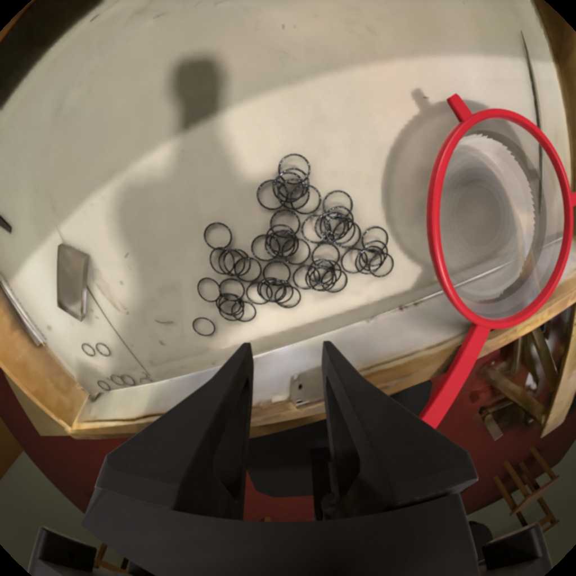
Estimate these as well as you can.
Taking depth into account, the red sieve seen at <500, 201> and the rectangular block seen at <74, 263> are 33.2 cm apart.
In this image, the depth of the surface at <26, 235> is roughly 15.5 cm.
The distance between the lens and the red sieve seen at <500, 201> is 14.6 cm.
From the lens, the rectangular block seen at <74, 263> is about 16.3 cm away.
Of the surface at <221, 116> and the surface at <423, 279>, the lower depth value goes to the surface at <221, 116>.
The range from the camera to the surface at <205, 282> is 18.5 cm.
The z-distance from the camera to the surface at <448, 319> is 16.5 cm.
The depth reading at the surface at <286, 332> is 20.9 cm.
